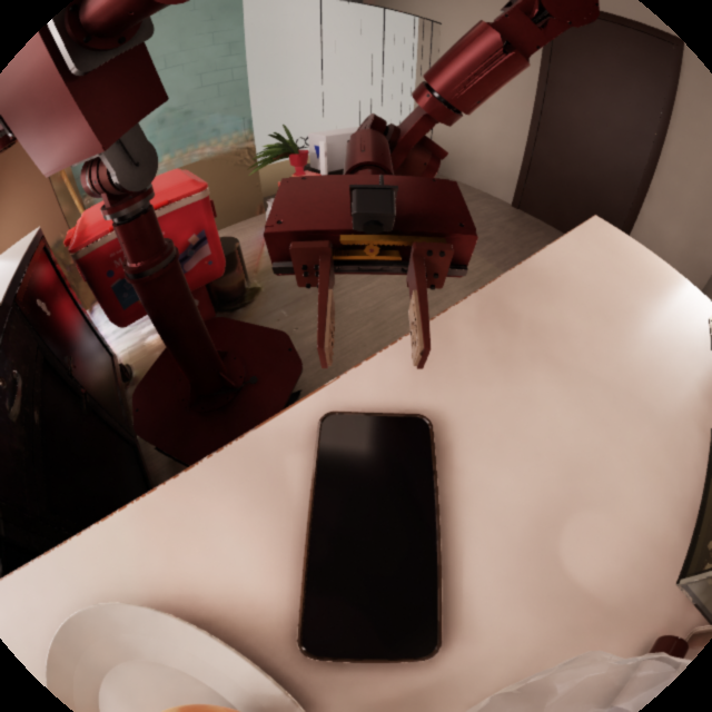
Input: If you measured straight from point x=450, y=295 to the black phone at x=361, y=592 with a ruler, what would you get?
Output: Somewhere around 1.621m.
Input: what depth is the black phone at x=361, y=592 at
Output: Its depth is about 0.130m.
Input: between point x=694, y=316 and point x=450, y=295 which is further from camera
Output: That's point x=450, y=295.
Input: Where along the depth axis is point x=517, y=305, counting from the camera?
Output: It's about 0.291m away.
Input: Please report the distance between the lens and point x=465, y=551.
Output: Depth: 0.150m.
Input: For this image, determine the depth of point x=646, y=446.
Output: Estimated at 0.181m.
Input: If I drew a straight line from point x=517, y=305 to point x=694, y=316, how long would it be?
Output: Roughly 0.417m in a straight line.
